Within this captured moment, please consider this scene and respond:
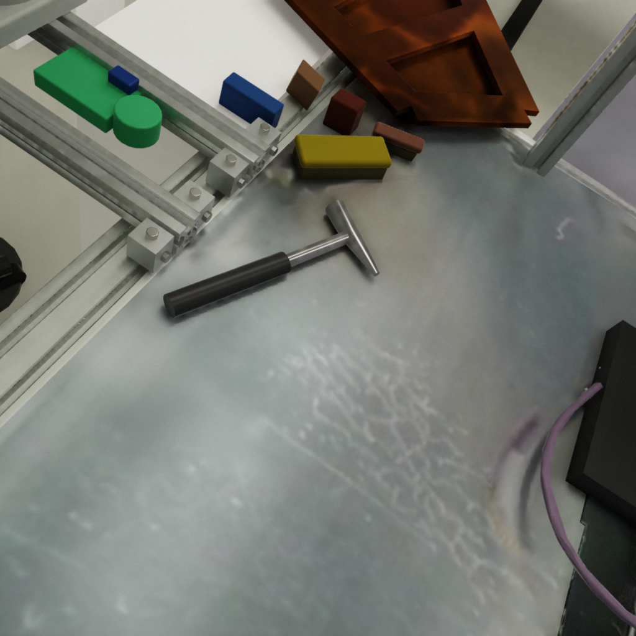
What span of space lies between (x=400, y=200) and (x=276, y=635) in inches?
16.41

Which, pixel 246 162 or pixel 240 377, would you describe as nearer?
pixel 240 377

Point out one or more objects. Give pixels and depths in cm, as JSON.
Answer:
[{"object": "reddish block", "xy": [399, 138], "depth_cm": 64.3}, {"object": "dark red block", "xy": [336, 117], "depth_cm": 64.8}, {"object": "yellow block", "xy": [335, 152], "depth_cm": 60.5}, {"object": "blue block", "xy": [248, 109], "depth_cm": 60.6}, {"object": "hammer", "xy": [344, 222], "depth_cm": 57.1}]

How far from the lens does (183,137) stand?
1.907 ft

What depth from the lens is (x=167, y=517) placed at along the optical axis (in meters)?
0.415

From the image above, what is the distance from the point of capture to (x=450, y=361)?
546mm

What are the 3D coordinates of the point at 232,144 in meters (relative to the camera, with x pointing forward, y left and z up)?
(0.561, 0.078, 0.158)

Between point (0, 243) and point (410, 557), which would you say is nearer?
point (410, 557)

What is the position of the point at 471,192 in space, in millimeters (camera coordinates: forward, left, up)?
(669, -167, 136)

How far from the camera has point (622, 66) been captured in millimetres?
604

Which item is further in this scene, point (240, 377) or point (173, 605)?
point (240, 377)

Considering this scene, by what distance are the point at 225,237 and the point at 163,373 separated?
5.66 inches

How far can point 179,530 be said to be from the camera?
1.355 ft

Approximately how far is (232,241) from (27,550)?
288 mm

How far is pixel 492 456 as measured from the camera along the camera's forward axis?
1.668ft

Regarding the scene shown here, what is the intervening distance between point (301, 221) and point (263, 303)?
0.103 m

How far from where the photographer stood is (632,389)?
0.558 meters

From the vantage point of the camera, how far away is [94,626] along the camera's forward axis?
1.221ft
